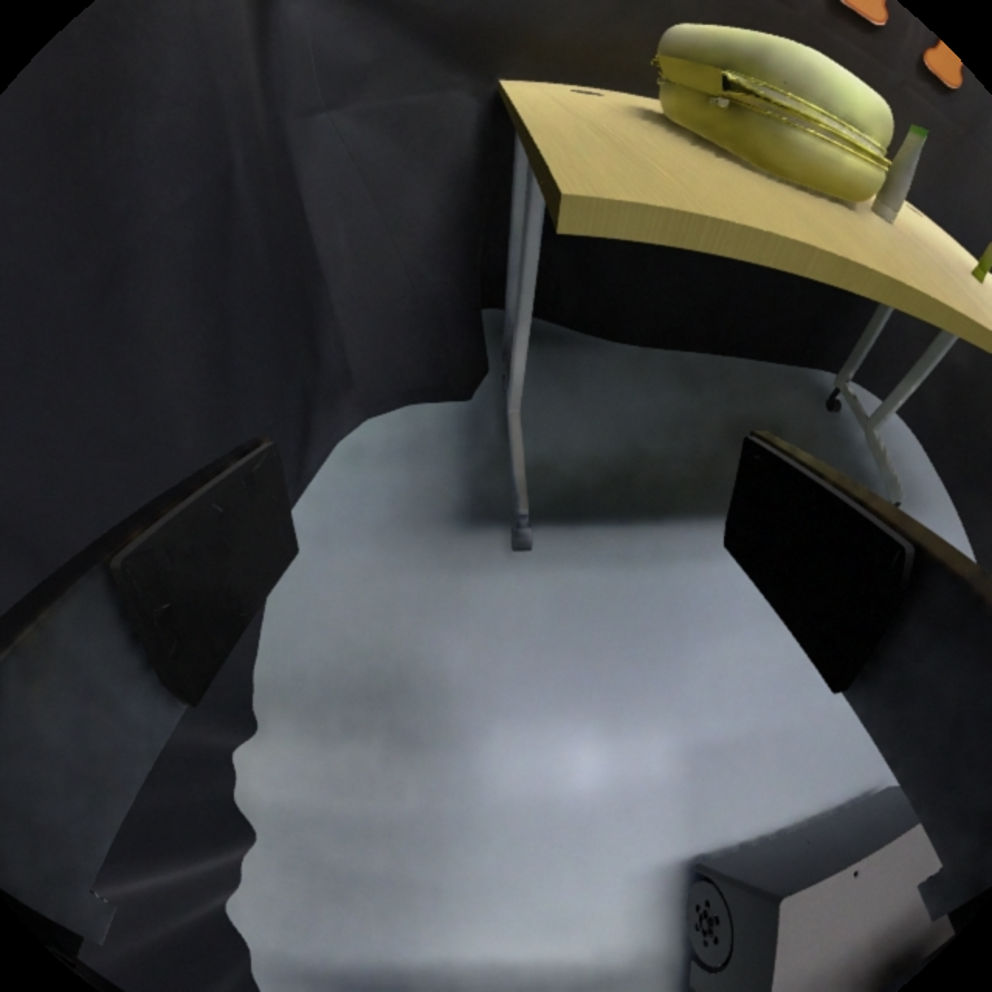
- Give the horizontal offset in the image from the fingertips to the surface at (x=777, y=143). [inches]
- 10.0 in right
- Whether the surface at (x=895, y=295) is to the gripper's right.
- yes
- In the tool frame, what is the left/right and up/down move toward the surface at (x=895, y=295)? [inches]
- 11.8 in right and 3.4 in up
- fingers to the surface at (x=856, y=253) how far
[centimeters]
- ~33.6 cm
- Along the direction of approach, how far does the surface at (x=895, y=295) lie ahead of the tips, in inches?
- ~7.2 in
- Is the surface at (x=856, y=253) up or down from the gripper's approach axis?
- up
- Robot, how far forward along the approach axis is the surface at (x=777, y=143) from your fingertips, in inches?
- ~11.5 in
